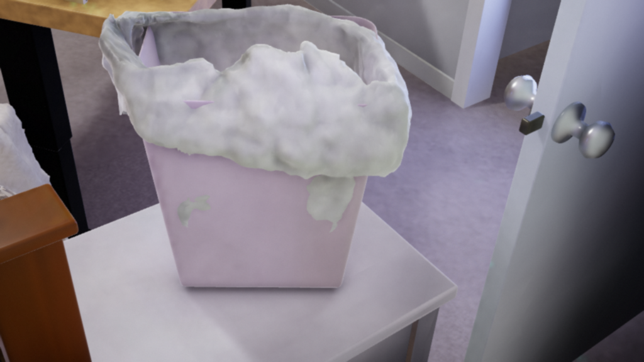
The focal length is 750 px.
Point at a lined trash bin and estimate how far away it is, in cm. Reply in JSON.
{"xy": [254, 125], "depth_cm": 65.1}
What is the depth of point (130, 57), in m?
0.678
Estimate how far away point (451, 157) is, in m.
2.208
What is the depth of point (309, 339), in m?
0.800
